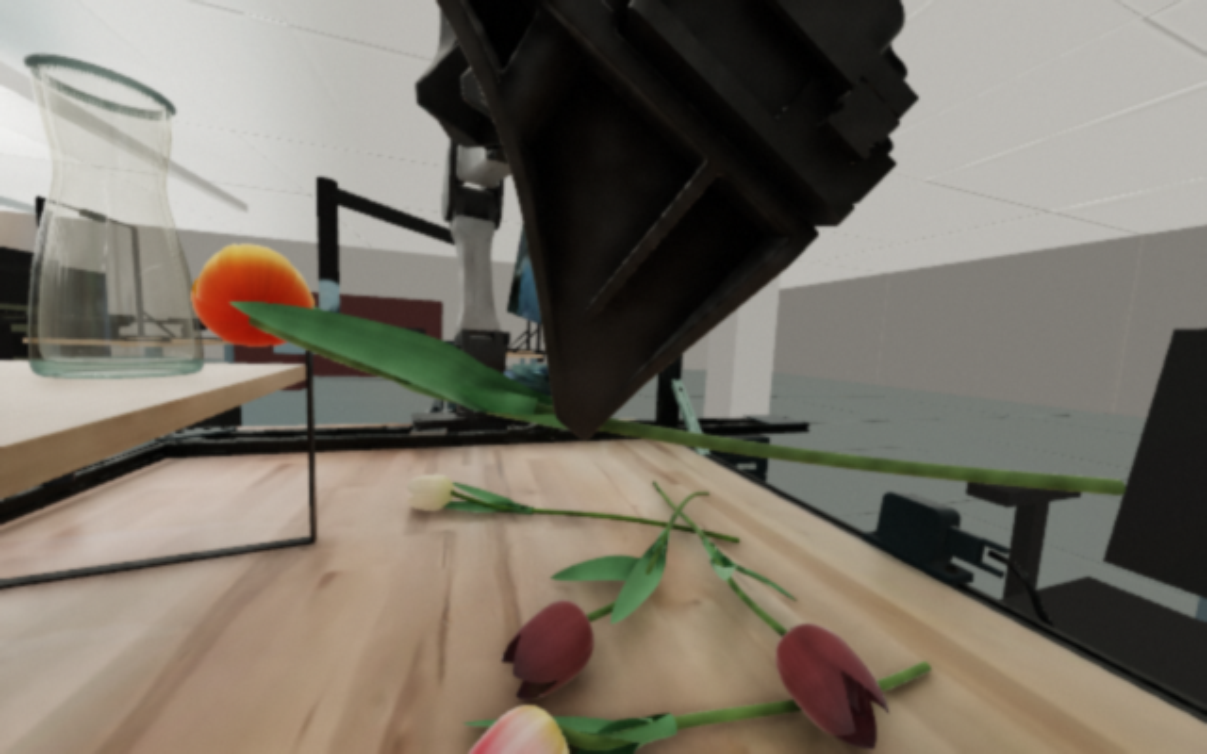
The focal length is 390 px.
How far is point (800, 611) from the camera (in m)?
0.265
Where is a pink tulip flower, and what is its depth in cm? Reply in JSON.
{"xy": [521, 726], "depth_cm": 14.3}
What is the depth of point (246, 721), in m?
0.175
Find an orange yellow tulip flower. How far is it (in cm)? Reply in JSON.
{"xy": [232, 310], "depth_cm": 12.9}
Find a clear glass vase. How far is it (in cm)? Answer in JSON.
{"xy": [138, 313], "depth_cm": 19.2}
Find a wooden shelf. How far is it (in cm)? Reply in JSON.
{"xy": [80, 413], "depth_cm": 11.9}
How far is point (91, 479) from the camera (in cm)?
40.9
